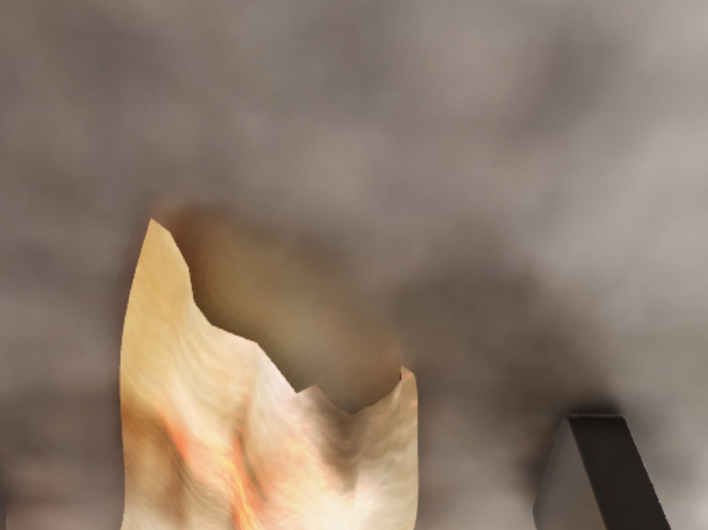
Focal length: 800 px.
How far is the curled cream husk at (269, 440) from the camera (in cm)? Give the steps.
Actual size ≈ 3.4 cm
Edges: (122, 433), (417, 448)
Apparent size = √((417 − 122)² + (448 − 433)²) = 295 px
Depth = focal length × actual size / apparent size = 800 × 3.4 / 295 = 9.2 cm
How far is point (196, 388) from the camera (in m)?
0.079
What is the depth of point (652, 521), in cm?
8.1
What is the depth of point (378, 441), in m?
0.087
